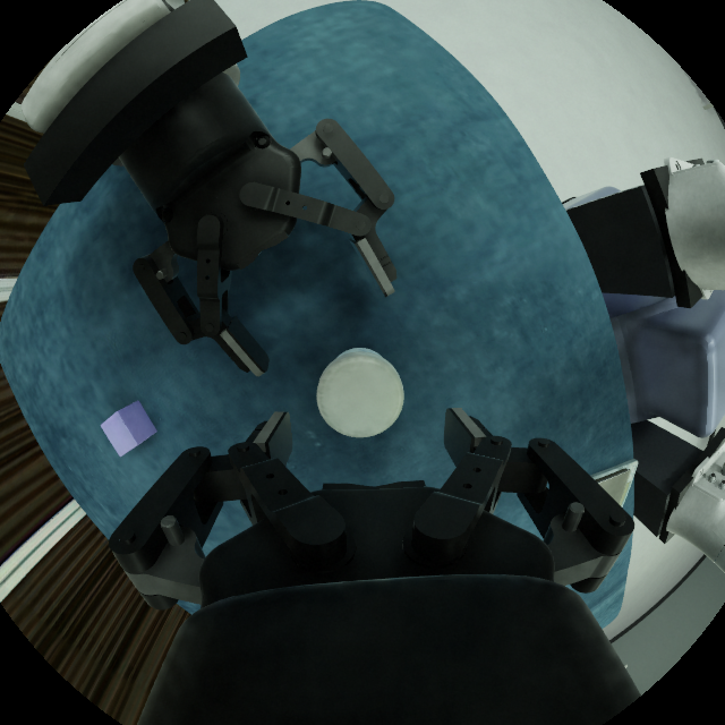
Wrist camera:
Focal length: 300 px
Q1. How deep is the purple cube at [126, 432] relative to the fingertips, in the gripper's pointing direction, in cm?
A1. 4.8

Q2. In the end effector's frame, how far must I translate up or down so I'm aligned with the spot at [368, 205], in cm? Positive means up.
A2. +11.5

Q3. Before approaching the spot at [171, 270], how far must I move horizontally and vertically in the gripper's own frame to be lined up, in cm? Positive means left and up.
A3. (+11.2, +8.5)

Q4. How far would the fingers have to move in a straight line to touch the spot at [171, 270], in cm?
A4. 14.1

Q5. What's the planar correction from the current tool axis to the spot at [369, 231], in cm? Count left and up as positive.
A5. (-0.1, +10.1)

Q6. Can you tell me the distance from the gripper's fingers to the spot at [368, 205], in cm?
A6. 11.6

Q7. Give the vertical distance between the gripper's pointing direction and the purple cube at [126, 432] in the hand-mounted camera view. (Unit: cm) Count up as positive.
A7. -4.0

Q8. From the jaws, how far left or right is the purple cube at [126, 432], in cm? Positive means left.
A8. +21.4

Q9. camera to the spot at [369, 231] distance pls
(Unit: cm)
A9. 15.2

